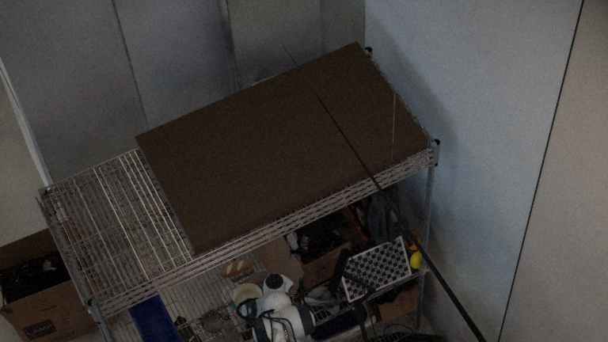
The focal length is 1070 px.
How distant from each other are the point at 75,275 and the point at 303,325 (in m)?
0.802

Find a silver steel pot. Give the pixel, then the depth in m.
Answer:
(215, 324), 4.467 m

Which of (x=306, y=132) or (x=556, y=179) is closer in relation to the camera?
(x=556, y=179)

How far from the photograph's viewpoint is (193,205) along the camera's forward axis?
3.667 m

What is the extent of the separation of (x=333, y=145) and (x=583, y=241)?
3.111ft

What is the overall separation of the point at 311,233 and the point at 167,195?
2.879 ft

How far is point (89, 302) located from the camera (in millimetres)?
3542

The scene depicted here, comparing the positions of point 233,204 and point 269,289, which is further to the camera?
point 269,289

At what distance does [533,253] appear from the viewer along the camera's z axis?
3.688m

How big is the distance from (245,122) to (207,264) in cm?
54.3

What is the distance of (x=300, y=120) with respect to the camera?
3.846m

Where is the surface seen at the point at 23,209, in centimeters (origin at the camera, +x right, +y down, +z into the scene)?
(-149.1, 20.4, 568.8)

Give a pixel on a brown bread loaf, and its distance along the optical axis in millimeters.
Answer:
[228,268], 4554 millimeters

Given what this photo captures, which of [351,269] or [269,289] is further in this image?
[351,269]

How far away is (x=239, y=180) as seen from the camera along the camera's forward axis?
12.192 ft

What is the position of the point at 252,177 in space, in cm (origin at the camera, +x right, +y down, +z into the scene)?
(-18.0, 2.3, 371.9)

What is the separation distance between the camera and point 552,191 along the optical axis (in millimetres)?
3346

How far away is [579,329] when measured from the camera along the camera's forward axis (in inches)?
141.50

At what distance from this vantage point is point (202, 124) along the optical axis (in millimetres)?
3854
